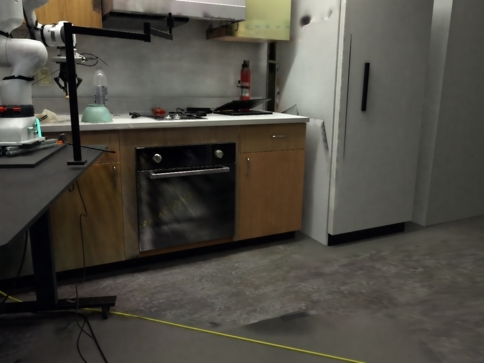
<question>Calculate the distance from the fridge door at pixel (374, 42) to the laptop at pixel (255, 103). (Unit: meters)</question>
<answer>0.86 m.</answer>
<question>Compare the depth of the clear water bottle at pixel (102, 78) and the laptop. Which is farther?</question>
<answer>The laptop.</answer>
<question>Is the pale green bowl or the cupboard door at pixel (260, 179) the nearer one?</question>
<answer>The pale green bowl.</answer>
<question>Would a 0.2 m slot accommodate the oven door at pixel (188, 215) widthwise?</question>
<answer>No.</answer>
